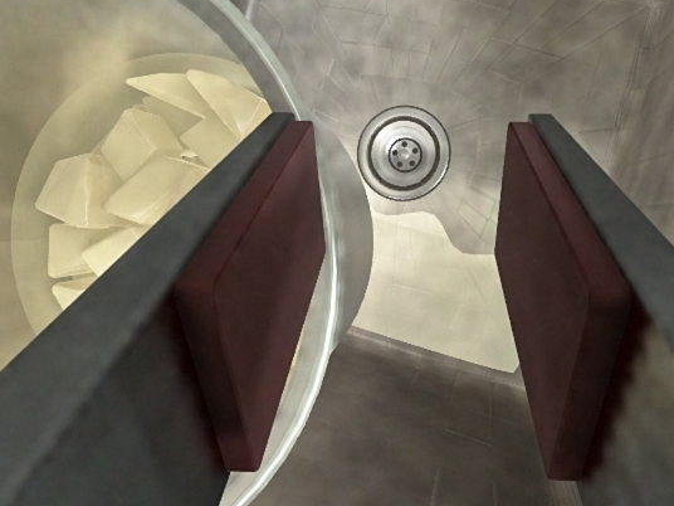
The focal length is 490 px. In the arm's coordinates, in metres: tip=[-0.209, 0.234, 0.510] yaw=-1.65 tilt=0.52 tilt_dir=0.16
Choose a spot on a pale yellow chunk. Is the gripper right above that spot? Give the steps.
Pale yellow chunk: at (233, 112)
Where the gripper would land: (475, 212)
Gap right in the picture ≈ -0.083 m
Gap up in the picture ≈ 0.035 m
Picture right, in the arm's axes = (cos(yaw), sin(yaw)) = (cos(-1.65), sin(-1.65)) = (-0.079, -0.997)
Picture up, in the arm's axes = (-sin(yaw), cos(yaw)) = (0.997, -0.079)
Move = gap right * picture right + gap up * picture up = -0.083 * (-0.079, -0.997) + 0.035 * (0.997, -0.079) = (0.041, 0.080) m
New position = tip + move = (-0.209, 0.234) + (0.041, 0.080) = (-0.168, 0.314) m
Distance to move = sqrt(0.041^2 + 0.080^2) = 0.090 m
Lined up (within 0.02 m)? 0.090 >= 0.02, so no
